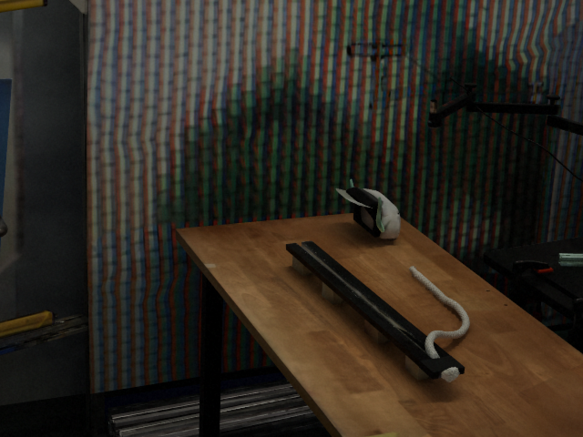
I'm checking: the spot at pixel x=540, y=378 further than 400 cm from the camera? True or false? false
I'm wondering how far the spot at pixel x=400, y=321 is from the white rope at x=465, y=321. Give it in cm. 19
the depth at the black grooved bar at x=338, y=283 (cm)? 253
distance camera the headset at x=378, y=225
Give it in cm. 287
